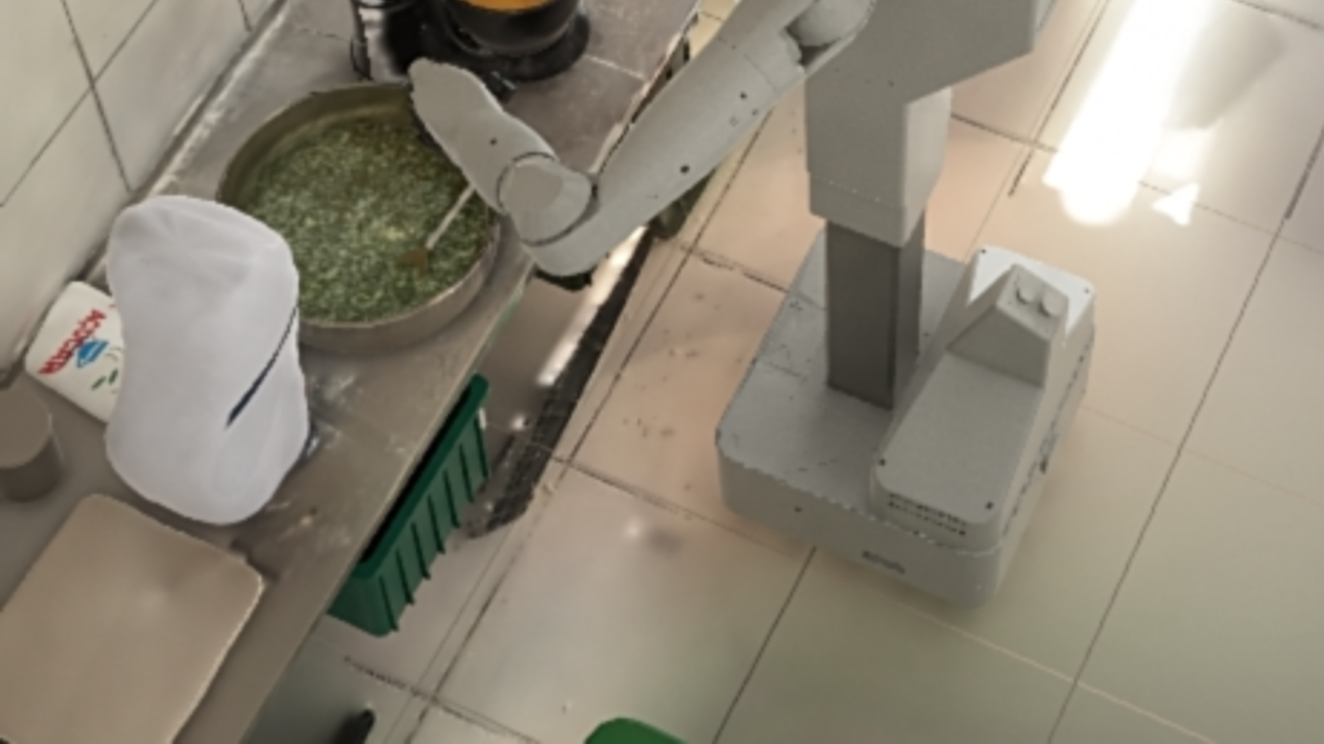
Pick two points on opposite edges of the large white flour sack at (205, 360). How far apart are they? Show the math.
Real span ≈ 23.8 cm
Endpoints: (124, 359), (298, 362)
Span in pixels = √((298 - 124)² + (362 - 359)²) = 174 px
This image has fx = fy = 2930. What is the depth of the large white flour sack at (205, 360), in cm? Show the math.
Depth = focal length × real span / span in pixels = 2930 × 23.8 / 174 = 400.8 cm
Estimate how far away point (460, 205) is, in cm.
416.2
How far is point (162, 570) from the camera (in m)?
3.88
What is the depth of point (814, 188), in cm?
429.5
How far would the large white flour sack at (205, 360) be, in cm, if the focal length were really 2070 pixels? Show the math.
Depth = focal length × real span / span in pixels = 2070 × 23.8 / 174 = 283.1 cm
